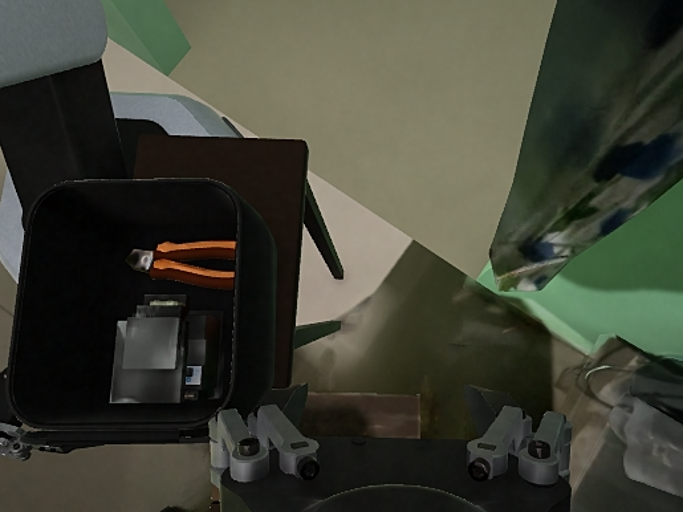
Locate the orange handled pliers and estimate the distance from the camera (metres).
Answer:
(198, 276), 0.423 metres

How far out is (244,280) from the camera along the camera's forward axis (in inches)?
12.95

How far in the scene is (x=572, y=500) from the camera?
2.300ft

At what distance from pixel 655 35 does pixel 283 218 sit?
0.332 metres

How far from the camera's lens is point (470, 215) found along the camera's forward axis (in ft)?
3.687

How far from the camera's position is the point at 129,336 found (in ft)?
1.164

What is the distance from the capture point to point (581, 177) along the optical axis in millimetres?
400

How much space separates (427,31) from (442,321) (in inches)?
32.46

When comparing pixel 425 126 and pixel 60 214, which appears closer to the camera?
pixel 60 214

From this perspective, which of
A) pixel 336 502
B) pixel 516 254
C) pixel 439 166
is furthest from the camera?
pixel 439 166

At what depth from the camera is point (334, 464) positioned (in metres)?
0.116

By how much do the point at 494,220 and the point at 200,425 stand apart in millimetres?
979

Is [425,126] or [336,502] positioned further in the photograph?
[425,126]

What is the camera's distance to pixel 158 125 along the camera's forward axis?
0.918 meters

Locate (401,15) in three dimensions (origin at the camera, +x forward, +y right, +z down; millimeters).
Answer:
(1288, 176, -678)

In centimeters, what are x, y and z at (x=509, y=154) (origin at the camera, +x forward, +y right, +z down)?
(115.6, 45.5, -26.7)

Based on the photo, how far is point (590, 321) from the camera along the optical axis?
0.829 m

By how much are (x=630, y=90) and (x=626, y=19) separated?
0.170 feet
